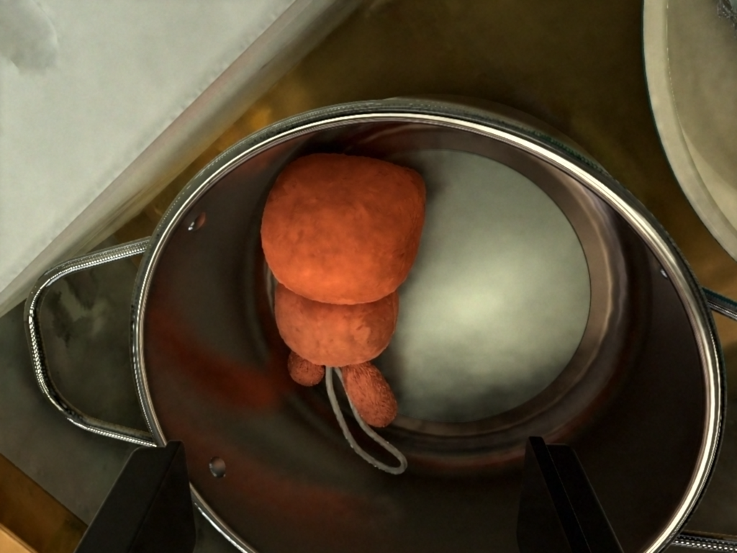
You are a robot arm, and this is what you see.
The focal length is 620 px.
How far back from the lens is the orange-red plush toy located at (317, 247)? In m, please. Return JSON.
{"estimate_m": 0.143}

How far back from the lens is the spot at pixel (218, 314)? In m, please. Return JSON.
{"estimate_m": 0.175}

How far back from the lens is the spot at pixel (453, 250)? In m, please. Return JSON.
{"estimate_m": 0.176}

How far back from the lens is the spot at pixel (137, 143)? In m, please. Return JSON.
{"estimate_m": 0.084}

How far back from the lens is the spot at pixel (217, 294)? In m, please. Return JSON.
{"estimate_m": 0.173}

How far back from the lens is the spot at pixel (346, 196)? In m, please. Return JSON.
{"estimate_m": 0.144}

